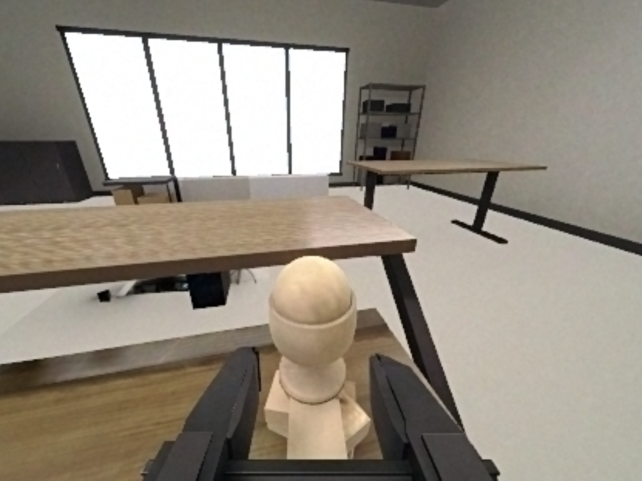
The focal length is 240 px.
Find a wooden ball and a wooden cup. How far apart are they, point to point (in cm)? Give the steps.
Wooden ball: pixel (312, 285), depth: about 11.0 cm
Wooden cup: pixel (323, 363), depth: about 11.7 cm
Difference across the image: about 4.0 cm
Depth difference = 11.7 - 11.0 = 0.7 cm
Straight-line distance = sqrt(difference across the image^2 + depth difference^2) = sqrt(4.0^2 + 0.7^2) = 4.1 cm
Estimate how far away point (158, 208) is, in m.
0.334
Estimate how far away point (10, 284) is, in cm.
17.5
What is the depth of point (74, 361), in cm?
25.7
